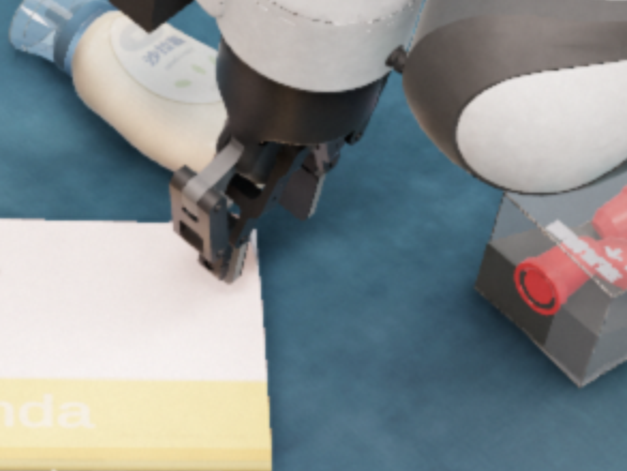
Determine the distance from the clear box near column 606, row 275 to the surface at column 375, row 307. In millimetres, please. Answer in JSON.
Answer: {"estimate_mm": 129}
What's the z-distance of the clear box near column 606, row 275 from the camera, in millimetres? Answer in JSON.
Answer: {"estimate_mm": 1087}
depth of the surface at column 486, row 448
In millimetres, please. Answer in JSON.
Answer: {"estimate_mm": 1108}
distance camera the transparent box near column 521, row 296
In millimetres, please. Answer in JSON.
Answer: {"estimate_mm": 1139}
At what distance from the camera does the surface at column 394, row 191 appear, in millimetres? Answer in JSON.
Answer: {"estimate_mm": 1204}
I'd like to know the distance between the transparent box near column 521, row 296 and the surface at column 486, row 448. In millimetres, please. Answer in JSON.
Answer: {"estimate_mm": 82}
